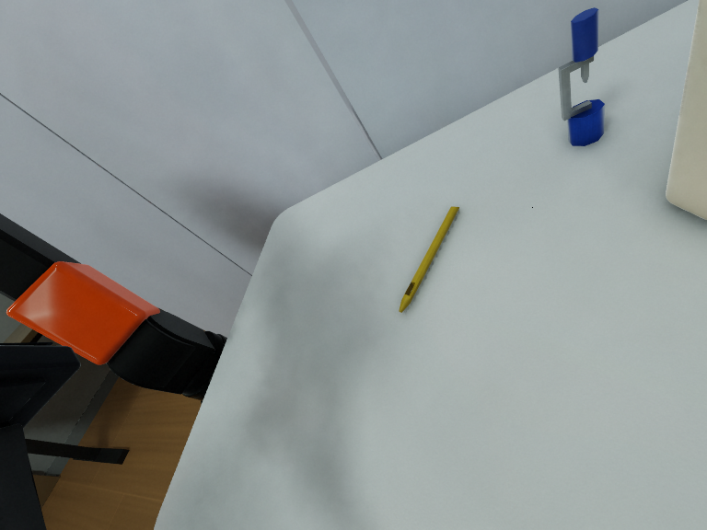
Seen from the camera, the spot at [453, 196] lies at a depth of 26 cm.
Of the spot at [544, 412] and the spot at [525, 259], the one nearer the lens is the spot at [544, 412].
The distance from the blue handled bracket at [578, 120] to the spot at [525, 259] is 12 cm.
The distance from the camera to the spot at [37, 148] is 44 cm.
Of the spot at [308, 157] and the blue handled bracket at [578, 120], nearest the camera position is the blue handled bracket at [578, 120].
In this photo, of the spot at [236, 84] and the spot at [678, 294], the more distant one is the spot at [236, 84].
As the crow flies, the spot at [678, 294] to the spot at [236, 84] is 44 cm.
